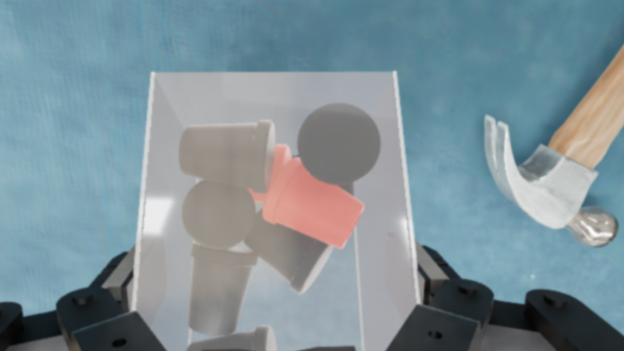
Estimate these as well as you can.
the surface at [425, 342] distance to camera (inches) ... 3.1
measured depth of the surface at [521, 324] (inches) ... 4.0
depth to the surface at [530, 166] (inches) ... 9.3
the surface at [438, 285] distance from viewpoint (inches) ... 4.5
the surface at [549, 322] depth from viewpoint (inches) ... 3.7
the surface at [473, 305] depth estimate (inches) ... 3.9
Euclidean distance the surface at [425, 342] to the surface at [530, 166] (inches) ... 7.5
